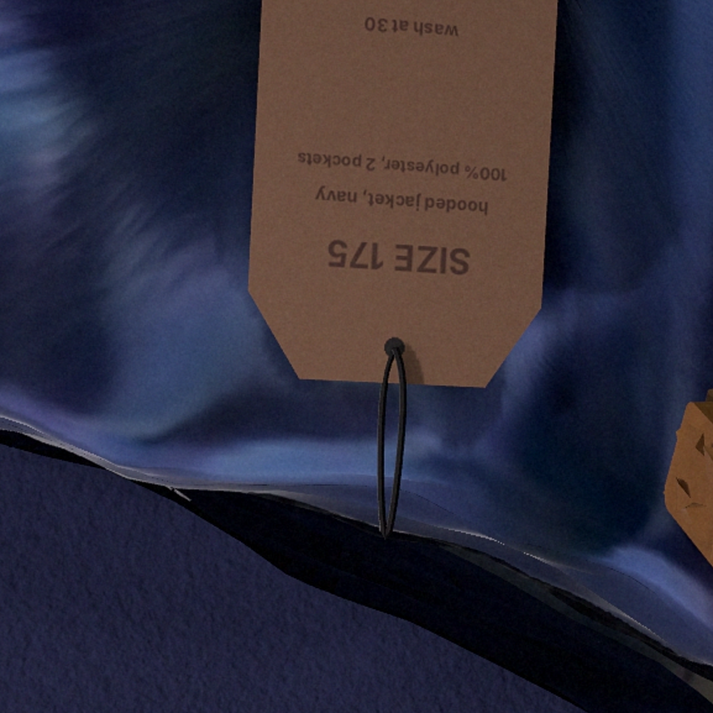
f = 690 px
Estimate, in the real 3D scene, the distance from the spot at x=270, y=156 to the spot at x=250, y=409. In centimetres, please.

about 5.4 centimetres

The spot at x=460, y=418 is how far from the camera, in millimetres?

about 164 millimetres

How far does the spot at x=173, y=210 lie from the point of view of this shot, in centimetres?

about 14.5 centimetres

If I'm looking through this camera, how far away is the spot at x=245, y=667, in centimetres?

about 19.8 centimetres

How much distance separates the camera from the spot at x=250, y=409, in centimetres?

about 15.3 centimetres

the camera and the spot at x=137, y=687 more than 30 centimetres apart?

no

